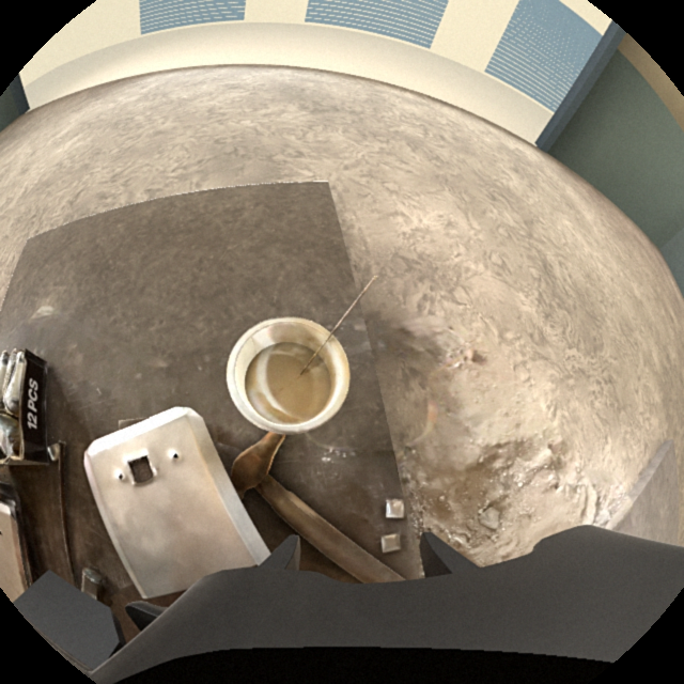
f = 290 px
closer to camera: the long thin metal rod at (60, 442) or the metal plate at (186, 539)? metal plate
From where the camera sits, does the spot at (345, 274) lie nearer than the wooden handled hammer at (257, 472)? nope
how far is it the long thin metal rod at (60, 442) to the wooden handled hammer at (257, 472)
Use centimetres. 27
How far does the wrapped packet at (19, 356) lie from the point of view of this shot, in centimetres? 21
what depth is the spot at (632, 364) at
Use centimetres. 57
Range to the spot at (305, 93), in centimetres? 81
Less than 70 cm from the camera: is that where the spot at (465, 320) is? yep
